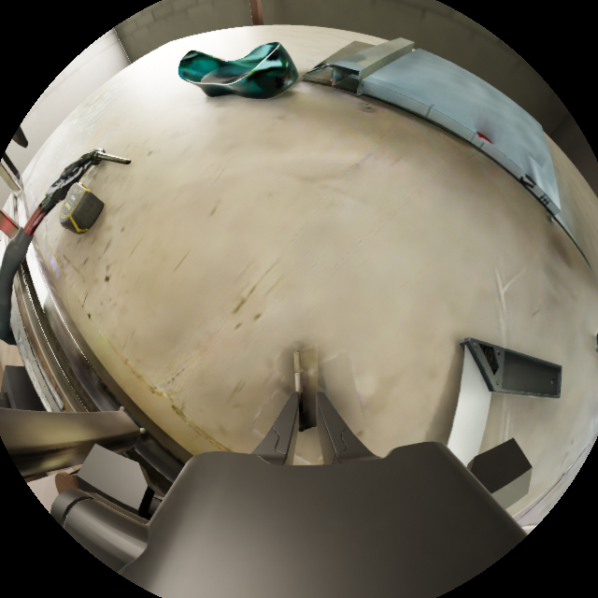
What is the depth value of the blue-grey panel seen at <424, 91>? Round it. ~0.21 m
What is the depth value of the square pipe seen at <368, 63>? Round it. ~0.20 m
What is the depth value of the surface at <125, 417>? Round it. ~0.12 m
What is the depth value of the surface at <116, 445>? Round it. ~0.09 m
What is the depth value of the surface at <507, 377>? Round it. ~0.13 m
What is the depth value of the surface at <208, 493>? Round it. ~0.02 m
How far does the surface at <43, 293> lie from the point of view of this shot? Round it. ~0.14 m
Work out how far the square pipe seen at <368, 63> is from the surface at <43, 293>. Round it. ~0.54 m
